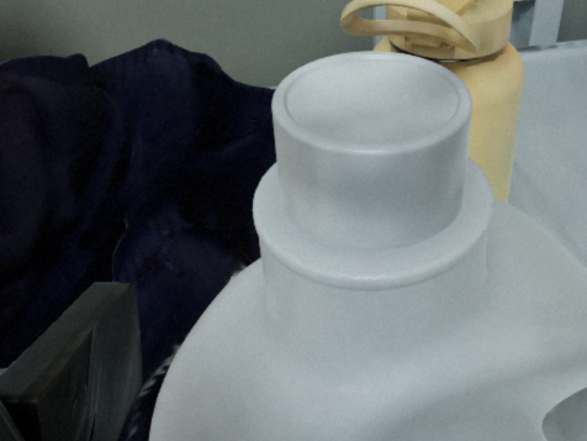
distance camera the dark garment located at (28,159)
The dark garment located at (28,159) is at a depth of 36.0 centimetres.

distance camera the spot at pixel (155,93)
The spot at pixel (155,93) is at a depth of 46.0 centimetres.

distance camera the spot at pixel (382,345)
The spot at pixel (382,345) is at a depth of 15.9 centimetres.

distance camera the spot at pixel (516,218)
The spot at pixel (516,218) is at a depth of 22.1 centimetres.

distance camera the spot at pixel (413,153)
The spot at pixel (413,153) is at a depth of 13.5 centimetres.

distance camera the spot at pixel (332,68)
The spot at pixel (332,68) is at a depth of 16.4 centimetres.

